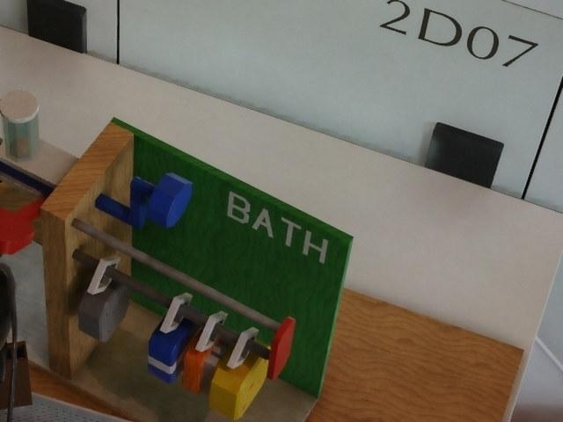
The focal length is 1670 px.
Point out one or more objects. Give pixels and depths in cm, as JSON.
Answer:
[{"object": "grey octagonal block", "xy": [110, 311], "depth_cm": 117.7}]

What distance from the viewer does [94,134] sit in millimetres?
1444

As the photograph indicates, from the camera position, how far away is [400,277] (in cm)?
138.4

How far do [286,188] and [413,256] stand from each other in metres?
0.124

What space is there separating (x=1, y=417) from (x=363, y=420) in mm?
277

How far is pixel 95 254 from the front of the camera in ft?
3.937

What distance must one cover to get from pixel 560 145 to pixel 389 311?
20.1 centimetres

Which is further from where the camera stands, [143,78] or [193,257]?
[143,78]

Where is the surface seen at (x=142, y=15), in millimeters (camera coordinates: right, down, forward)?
(-120, -169, 1440)

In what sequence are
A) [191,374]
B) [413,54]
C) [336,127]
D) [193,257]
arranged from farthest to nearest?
[336,127]
[413,54]
[193,257]
[191,374]

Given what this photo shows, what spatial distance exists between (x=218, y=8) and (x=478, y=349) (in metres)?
0.356

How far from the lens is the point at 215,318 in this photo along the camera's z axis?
3.690 ft

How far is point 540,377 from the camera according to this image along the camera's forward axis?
5.234 feet

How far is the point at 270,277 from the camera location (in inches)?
47.27

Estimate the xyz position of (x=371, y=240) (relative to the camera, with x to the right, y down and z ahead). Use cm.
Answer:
(7.6, 2.5, 140.3)

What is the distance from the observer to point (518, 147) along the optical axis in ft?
4.611

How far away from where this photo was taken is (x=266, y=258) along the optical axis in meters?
1.186

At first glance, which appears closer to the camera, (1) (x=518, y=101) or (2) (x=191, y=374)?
(2) (x=191, y=374)
